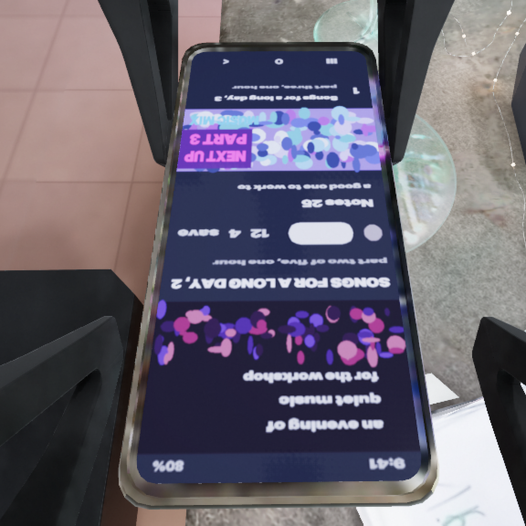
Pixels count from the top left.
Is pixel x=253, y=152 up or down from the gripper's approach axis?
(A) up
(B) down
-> A
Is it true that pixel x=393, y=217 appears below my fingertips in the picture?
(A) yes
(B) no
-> B
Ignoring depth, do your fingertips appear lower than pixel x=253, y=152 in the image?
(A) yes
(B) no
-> A
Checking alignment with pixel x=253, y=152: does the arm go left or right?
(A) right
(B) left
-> B
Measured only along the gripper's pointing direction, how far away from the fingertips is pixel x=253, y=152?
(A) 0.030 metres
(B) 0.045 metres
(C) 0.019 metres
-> B
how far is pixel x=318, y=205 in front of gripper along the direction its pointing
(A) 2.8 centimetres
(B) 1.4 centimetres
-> A
